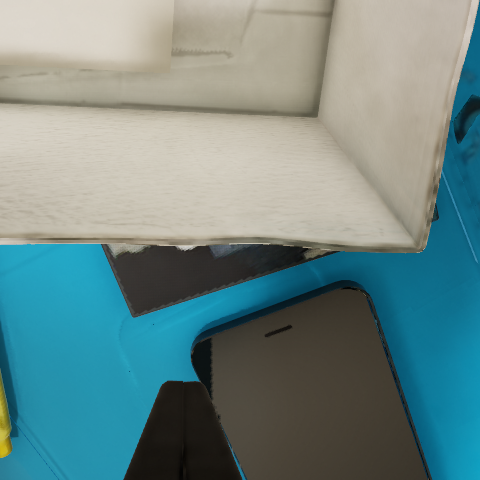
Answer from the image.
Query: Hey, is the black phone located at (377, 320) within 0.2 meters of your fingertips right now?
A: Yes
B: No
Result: A
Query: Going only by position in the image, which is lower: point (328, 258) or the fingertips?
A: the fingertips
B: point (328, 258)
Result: A
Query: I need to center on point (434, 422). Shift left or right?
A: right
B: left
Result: A
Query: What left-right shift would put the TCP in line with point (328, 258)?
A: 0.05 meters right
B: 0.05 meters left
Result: A
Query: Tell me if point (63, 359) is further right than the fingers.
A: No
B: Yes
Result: A
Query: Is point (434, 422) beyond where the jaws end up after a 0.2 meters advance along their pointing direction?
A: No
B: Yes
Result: A
